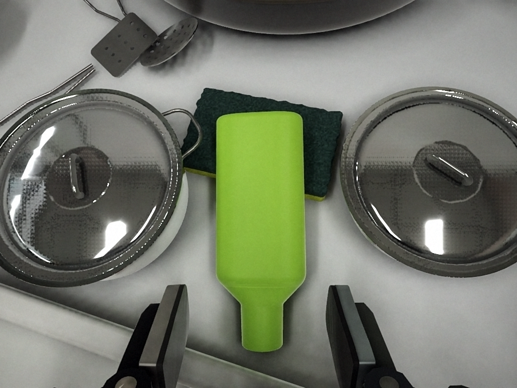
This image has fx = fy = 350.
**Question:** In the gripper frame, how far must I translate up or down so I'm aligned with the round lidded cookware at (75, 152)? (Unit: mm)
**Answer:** 41 mm up

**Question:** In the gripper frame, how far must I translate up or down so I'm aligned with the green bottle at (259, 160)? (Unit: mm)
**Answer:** 41 mm up

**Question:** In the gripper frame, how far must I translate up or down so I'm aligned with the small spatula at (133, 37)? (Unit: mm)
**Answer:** 92 mm up

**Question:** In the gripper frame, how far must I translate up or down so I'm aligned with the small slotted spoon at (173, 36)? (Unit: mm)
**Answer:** 93 mm up

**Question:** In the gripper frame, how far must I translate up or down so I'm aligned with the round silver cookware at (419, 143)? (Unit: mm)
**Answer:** 45 mm up

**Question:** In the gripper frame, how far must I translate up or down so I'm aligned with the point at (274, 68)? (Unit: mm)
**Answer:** 73 mm up

